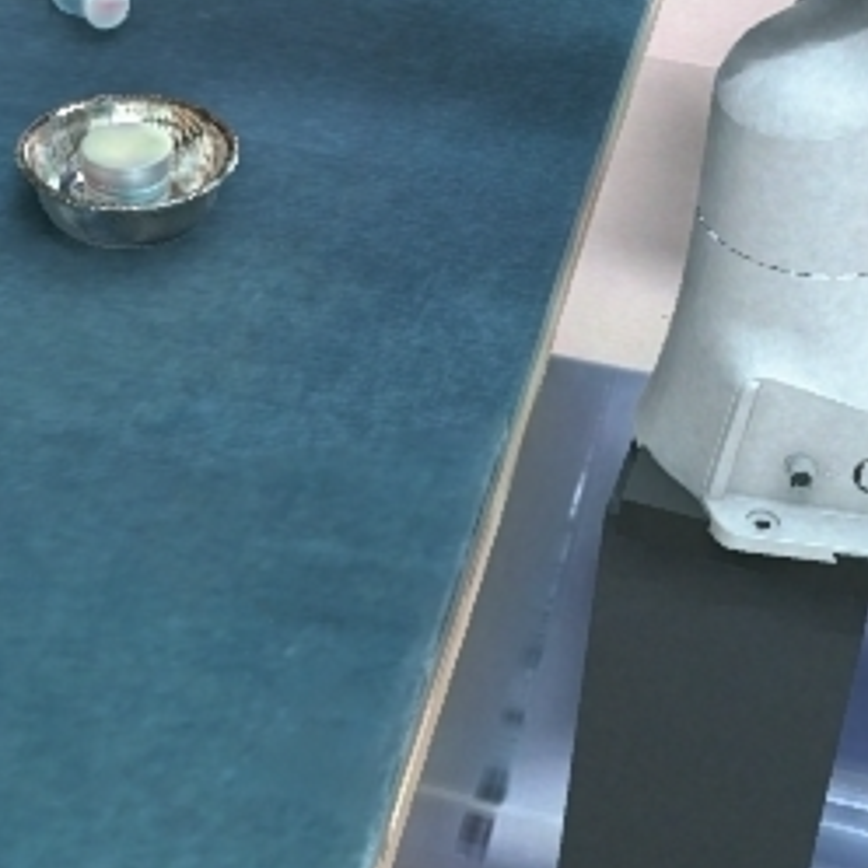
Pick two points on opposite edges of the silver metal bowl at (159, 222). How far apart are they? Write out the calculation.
True span ≈ 12.2 cm
Edges: (21, 171), (231, 171)
Span in pixels = 231 − 21 = 210 px
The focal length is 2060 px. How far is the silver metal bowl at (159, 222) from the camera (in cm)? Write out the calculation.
Distance = focal length × true span / span in pixels = 2060 × 12.2 / 210 = 119.7 cm
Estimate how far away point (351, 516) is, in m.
1.040
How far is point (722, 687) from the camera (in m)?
1.093
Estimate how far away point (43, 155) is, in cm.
125.8
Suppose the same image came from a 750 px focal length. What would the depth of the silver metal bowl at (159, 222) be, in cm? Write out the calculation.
Distance = focal length × true span / span in pixels = 750 × 12.2 / 210 = 43.6 cm
